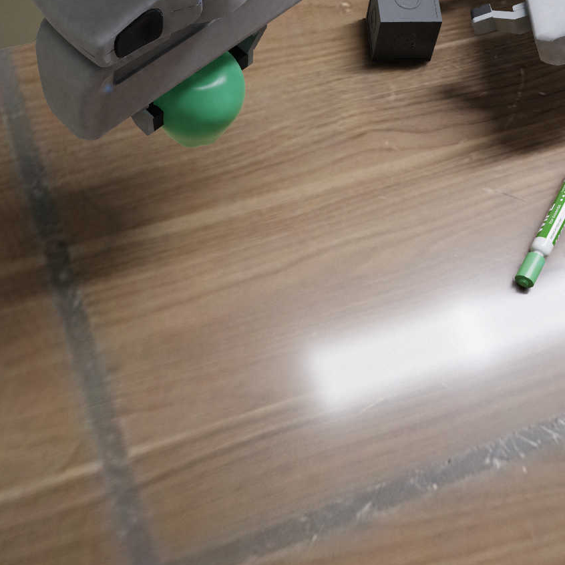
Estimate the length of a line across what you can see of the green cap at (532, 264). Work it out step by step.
True span ≈ 2.9 cm
Opposite edges: (522, 285), (538, 253)
Span in pixels = sqrt((538 - 522)^2 + (285 - 253)^2) = 36 px
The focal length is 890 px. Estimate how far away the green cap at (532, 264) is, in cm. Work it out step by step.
Depth = focal length * true span / span in pixels = 890 * 2.9 / 36 = 71.7 cm
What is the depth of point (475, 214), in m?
0.752
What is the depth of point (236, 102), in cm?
61.0
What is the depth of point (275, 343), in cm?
68.7
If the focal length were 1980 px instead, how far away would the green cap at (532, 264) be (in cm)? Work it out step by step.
Depth = focal length * true span / span in pixels = 1980 * 2.9 / 36 = 159.5 cm
